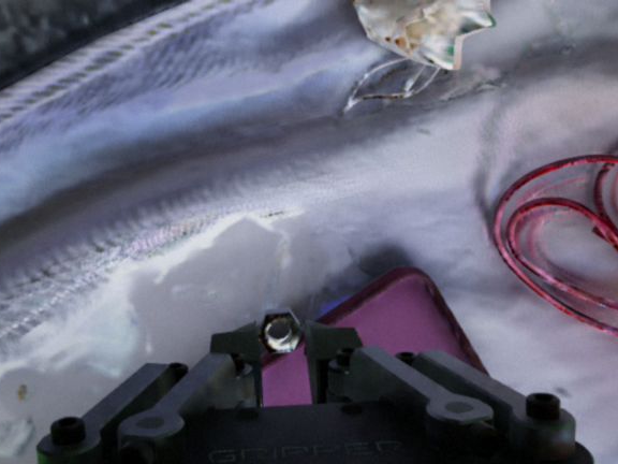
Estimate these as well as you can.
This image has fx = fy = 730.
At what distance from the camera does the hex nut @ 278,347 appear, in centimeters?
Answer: Roughly 23 cm.
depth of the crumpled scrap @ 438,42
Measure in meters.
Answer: Depth: 0.26 m.
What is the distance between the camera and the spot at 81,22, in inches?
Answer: Estimated at 10 in.
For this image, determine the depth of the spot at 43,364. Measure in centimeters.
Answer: Somewhere near 27 cm.
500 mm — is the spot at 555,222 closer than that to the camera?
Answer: Yes
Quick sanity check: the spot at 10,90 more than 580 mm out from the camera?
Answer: No
